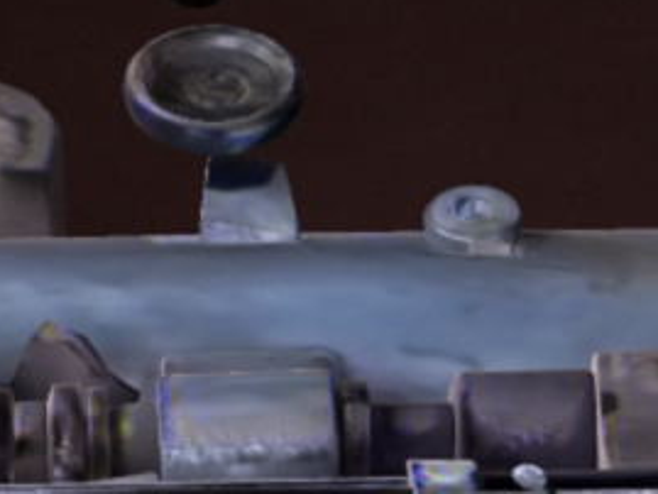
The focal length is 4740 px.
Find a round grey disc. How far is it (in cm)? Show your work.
Location: (187, 79)
Edge pixels: (127, 104), (303, 75)
Size in the image = √((303 − 127)² + (104 − 75)²) = 178 px
Real size ≈ 5.0 cm
Distance from the camera = focal length × real size ÷ size in the image = 4740 × 5.0 ÷ 178 = 133.1 cm
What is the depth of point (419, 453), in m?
1.18
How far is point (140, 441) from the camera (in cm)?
117.2
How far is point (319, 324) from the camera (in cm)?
124.4
